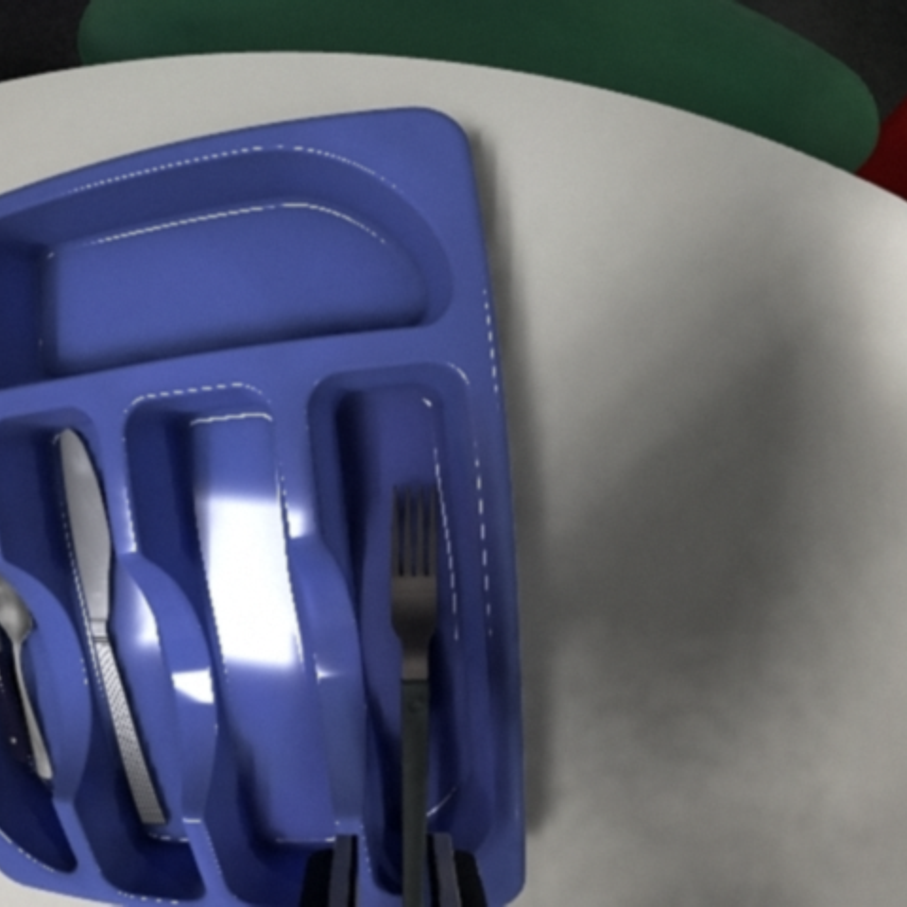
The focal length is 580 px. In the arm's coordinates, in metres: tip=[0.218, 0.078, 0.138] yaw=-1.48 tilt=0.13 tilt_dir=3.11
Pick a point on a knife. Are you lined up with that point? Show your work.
Knife: pixel (93, 550)
Spot straight below the gripper: (392, 700)
Gap right in the image ≈ -0.136 m
Gap up in the image ≈ 0.067 m
Image right, in the arm's axes = (cos(yaw), sin(yaw)) = (cos(-1.48), sin(-1.48)) = (0.091, -0.996)
Image up, in the arm's axes = (-sin(yaw), cos(yaw)) = (0.996, 0.091)
Move = gap right * image right + gap up * image up = -0.136 * (0.091, -0.996) + 0.067 * (0.996, 0.091) = (0.054, 0.142) m
Target = tip + move = (0.218, 0.078) + (0.054, 0.142) = (0.272, 0.220) m
Length of the move = sqrt(0.054^2 + 0.142^2) = 0.152 m
Lined up (within 0.02 m)? 0.152 >= 0.02, so no
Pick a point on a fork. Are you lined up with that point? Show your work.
Fork: pixel (414, 711)
Spot straight below the gripper: (392, 700)
Gap right in the image ≈ 0.009 m
Gap up in the image ≈ 0.008 m
Image right, in the arm's axes = (cos(yaw), sin(yaw)) = (cos(-1.48), sin(-1.48)) = (0.091, -0.996)
Image up, in the arm's axes = (-sin(yaw), cos(yaw)) = (0.996, 0.091)
Move = gap right * image right + gap up * image up = 0.009 * (0.091, -0.996) + 0.008 * (0.996, 0.091) = (0.009, -0.008) m
Target = tip + move = (0.218, 0.078) + (0.009, -0.008) = (0.227, 0.070) m
Length of the move = sqrt(0.009^2 + (-0.008)^2) = 0.012 m
Lined up (within 0.02 m)? 0.012 < 0.02, so yes
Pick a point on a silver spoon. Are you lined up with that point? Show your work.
Silver spoon: pixel (4, 599)
Spot straight below the gripper: (392, 700)
Gap right in the image ≈ -0.193 m
Gap up in the image ≈ 0.038 m
Image right, in the arm's axes = (cos(yaw), sin(yaw)) = (cos(-1.48), sin(-1.48)) = (0.091, -0.996)
Image up, in the arm's axes = (-sin(yaw), cos(yaw)) = (0.996, 0.091)
Move = gap right * image right + gap up * image up = -0.193 * (0.091, -0.996) + 0.038 * (0.996, 0.091) = (0.020, 0.196) m
Target = tip + move = (0.218, 0.078) + (0.020, 0.196) = (0.238, 0.274) m
Length of the move = sqrt(0.020^2 + 0.196^2) = 0.197 m
Lined up (within 0.02 m)? 0.197 >= 0.02, so no
